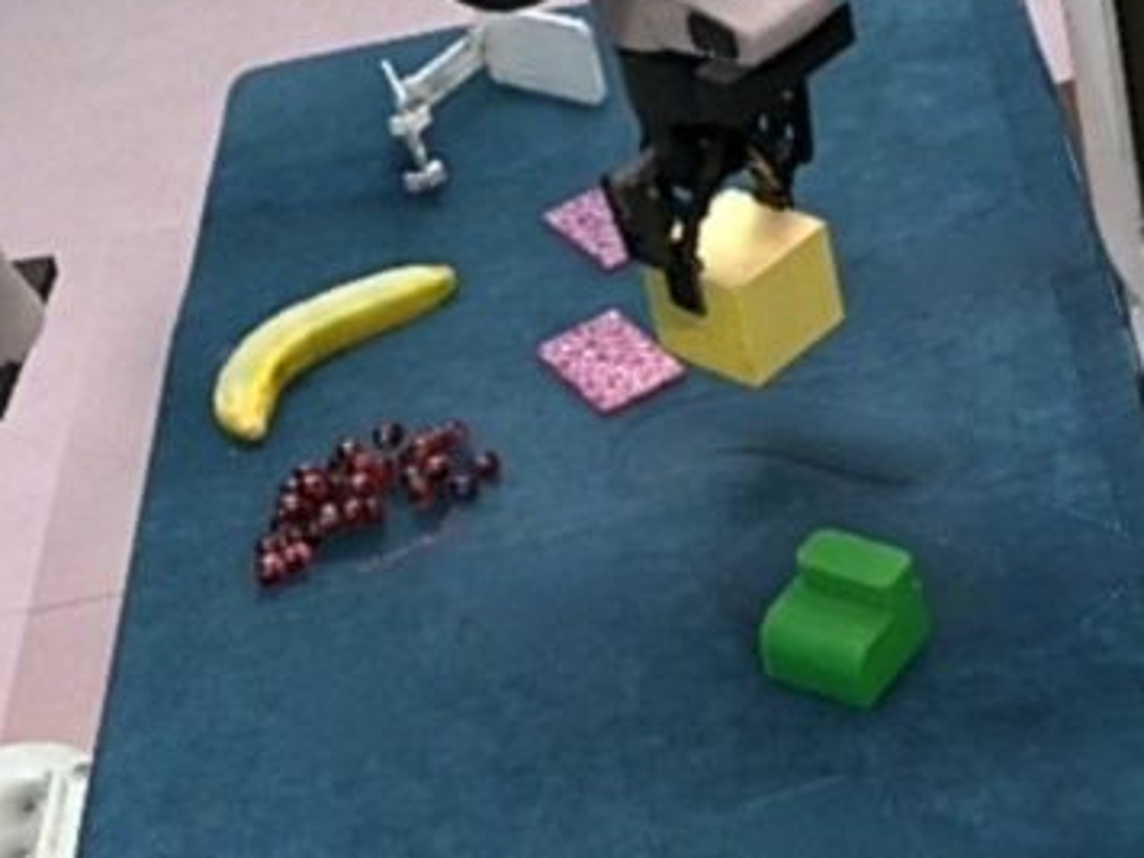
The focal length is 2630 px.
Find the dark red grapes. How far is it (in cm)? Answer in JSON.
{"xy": [294, 531], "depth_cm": 152.0}
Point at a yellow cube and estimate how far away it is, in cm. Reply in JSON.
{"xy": [798, 287], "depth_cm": 142.7}
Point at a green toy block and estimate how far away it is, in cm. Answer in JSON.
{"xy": [837, 596], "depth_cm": 135.6}
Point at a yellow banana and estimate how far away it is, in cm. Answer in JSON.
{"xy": [261, 380], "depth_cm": 163.8}
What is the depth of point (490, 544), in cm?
150.5
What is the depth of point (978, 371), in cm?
154.1
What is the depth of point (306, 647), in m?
1.467
